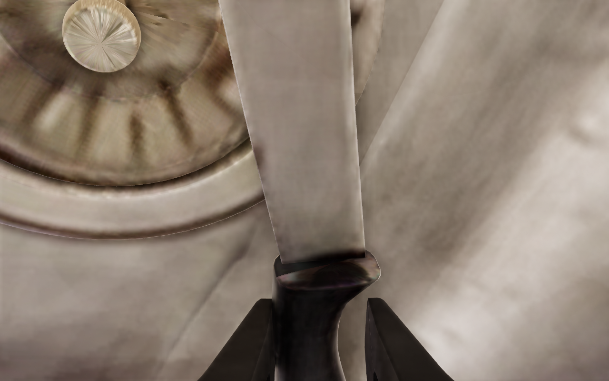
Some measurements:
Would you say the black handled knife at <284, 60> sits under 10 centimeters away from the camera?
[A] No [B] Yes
B
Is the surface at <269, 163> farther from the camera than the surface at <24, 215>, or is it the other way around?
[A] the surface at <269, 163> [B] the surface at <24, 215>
B
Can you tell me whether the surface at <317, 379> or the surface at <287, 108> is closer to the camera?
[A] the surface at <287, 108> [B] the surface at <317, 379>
A
